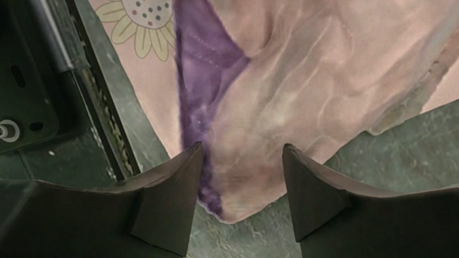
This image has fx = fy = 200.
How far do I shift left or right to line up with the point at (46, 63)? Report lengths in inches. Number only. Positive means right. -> -5.6
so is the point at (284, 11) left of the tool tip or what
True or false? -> false
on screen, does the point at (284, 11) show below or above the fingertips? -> above
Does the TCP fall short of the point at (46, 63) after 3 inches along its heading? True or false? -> false
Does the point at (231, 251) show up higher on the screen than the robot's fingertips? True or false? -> false
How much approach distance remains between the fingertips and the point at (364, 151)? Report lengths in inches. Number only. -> 0.4
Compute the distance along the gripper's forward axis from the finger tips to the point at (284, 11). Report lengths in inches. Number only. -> 3.2
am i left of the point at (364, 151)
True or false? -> true
